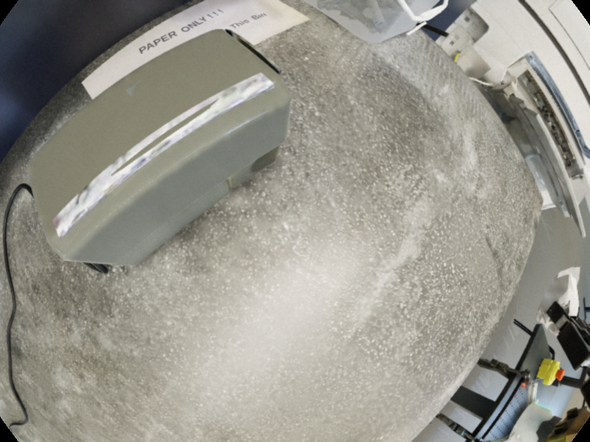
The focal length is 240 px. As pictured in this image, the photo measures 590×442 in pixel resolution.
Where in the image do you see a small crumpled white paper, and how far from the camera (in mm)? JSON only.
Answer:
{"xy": [558, 288], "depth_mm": 181}

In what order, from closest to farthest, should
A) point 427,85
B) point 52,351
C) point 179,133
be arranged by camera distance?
point 179,133
point 52,351
point 427,85

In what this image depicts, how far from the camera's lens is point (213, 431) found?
0.531 feet

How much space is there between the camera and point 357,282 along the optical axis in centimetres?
20.6

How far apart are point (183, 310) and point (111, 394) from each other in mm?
134

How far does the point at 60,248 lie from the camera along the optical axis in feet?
0.270

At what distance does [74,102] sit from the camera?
0.176m

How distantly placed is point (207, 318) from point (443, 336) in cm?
24.6

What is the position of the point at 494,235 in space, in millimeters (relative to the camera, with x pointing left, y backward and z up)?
(-267, -250, -19)

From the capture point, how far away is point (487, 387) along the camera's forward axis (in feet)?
3.882

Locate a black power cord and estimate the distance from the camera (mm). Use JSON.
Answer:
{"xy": [20, 188], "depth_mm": 142}

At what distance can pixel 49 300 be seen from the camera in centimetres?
14.7

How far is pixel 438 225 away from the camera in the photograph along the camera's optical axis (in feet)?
0.760

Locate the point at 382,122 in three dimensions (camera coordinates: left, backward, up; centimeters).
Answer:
(-9.4, -23.6, 10.6)

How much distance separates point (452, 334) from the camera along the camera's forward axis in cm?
21.9

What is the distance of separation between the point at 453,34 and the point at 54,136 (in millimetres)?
856

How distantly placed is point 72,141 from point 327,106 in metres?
0.218

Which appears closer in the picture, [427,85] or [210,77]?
[210,77]

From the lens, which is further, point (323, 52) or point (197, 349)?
point (323, 52)
